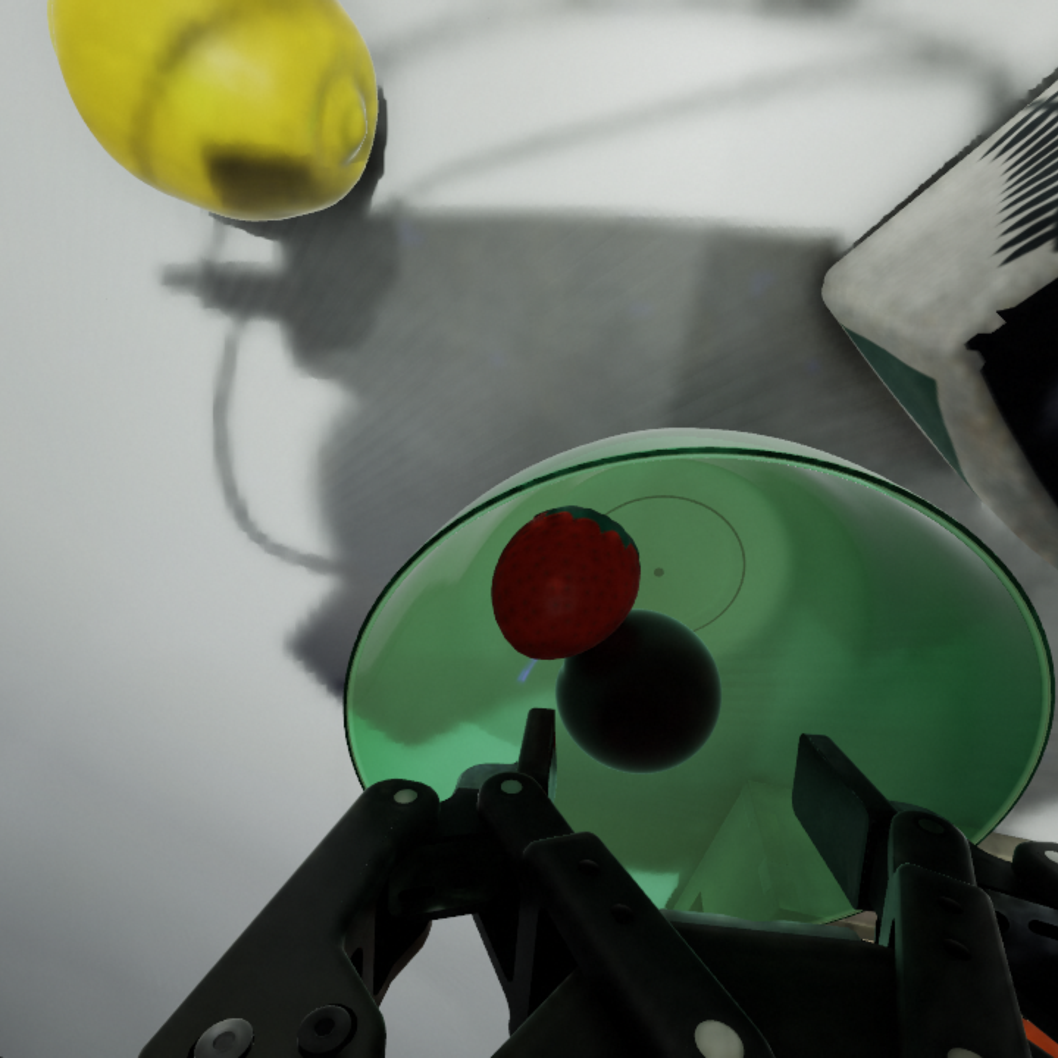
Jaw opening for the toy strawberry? 1.8 in
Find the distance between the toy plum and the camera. 6.8 in
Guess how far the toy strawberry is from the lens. 6.4 in
